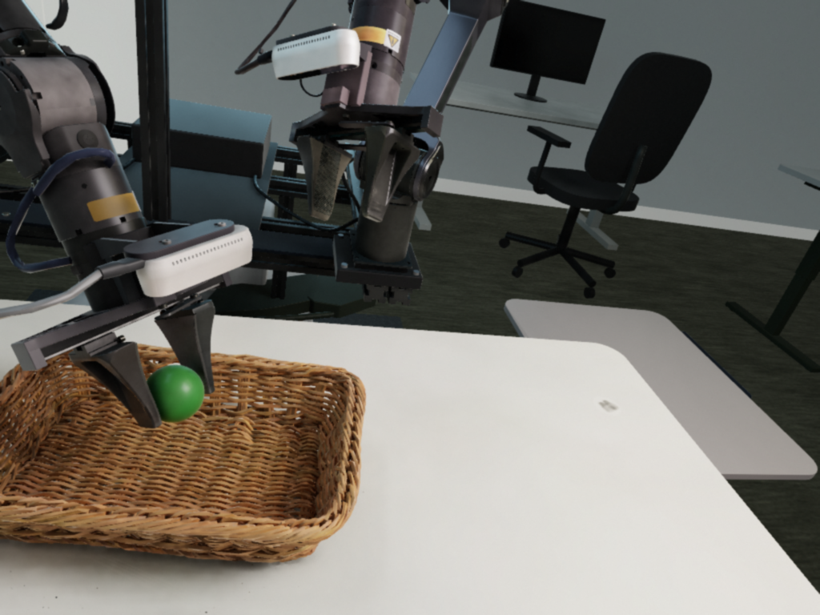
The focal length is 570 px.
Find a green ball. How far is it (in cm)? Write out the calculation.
Position in the image: (181, 401)
Opposite edges: (168, 365), (188, 417)
Size in the image = sqrt((188 - 168)^2 + (417 - 365)^2) = 56 px
Actual size: about 4.3 cm
Depth = focal length * actual size / size in the image = 570 * 4.3 / 56 = 43.8 cm
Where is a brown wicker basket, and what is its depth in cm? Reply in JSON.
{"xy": [311, 524], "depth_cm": 39.3}
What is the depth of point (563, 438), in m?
0.636
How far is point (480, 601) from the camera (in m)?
0.444
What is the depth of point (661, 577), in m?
0.496
